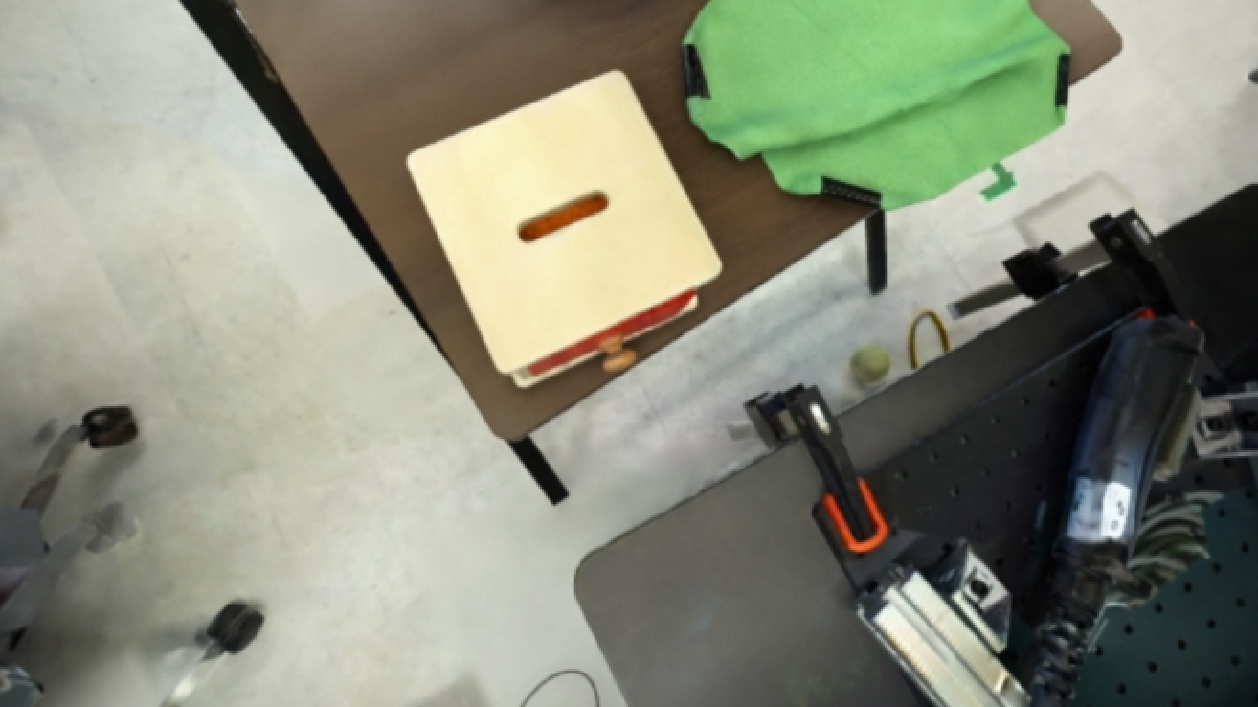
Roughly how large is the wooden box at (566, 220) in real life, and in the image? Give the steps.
Real size ~ 17.8 cm
Opposite edges: (517, 109), (629, 363)
Size in pixels = sqrt((629 - 517)**2 + (363 - 109)**2) = 278 px
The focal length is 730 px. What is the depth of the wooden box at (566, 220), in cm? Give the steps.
Depth = focal length * real size / size in pixels = 730 * 17.8 / 278 = 46.7 cm
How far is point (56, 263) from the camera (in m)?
1.210
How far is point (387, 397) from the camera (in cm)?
119.6
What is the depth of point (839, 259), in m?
1.317
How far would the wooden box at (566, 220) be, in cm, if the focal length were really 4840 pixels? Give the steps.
Depth = focal length * real size / size in pixels = 4840 * 17.8 / 278 = 309.9 cm
